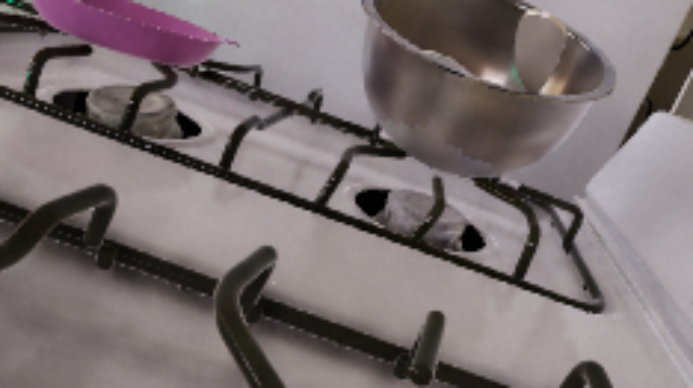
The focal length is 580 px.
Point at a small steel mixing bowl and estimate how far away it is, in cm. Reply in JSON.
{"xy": [424, 122], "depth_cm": 34.8}
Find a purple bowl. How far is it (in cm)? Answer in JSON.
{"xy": [116, 34], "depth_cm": 34.0}
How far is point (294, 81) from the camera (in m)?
0.620
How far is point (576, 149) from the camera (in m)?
0.604
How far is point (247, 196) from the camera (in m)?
0.296
